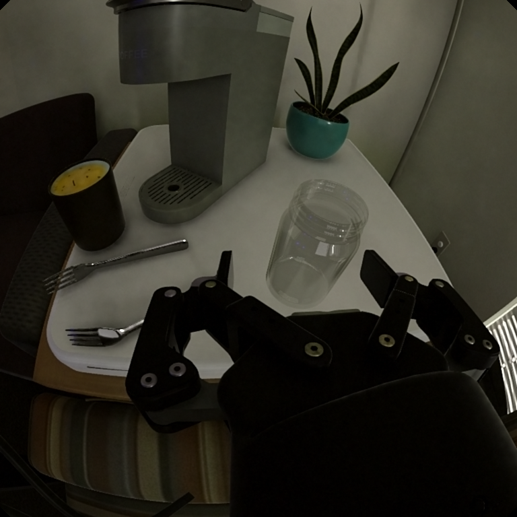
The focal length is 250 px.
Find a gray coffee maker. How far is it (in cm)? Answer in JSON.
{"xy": [199, 38], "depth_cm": 16.3}
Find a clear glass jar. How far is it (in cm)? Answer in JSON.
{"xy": [314, 252], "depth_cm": 20.2}
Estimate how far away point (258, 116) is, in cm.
34.7
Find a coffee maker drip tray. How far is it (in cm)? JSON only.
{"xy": [196, 207], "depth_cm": 33.3}
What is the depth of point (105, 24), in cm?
40.3
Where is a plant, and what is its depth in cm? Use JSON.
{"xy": [316, 136], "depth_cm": 45.2}
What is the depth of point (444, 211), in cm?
72.4
